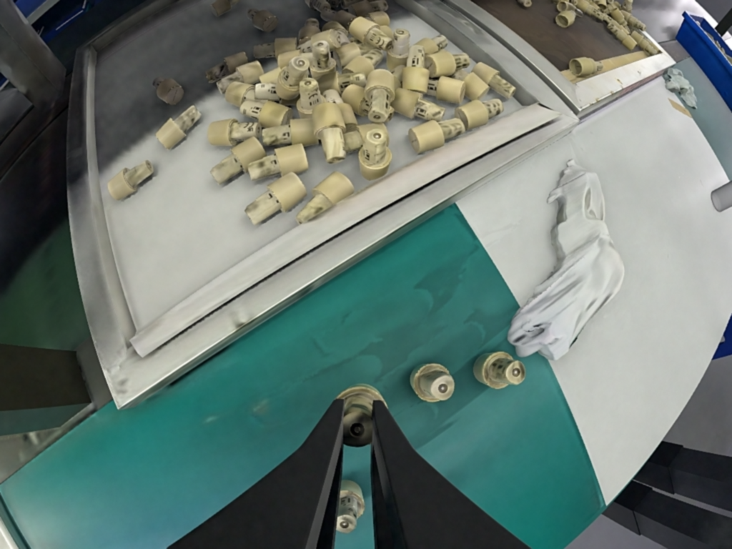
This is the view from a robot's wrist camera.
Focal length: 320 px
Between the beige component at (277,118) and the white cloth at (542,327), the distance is 23.1 cm.
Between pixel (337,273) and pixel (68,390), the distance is 22.5 cm.
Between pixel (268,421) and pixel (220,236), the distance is 12.5 cm.
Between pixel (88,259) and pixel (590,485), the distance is 42.8 cm.
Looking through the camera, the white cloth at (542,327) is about 18.5 cm away.
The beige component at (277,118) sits 20.7 cm from the camera.
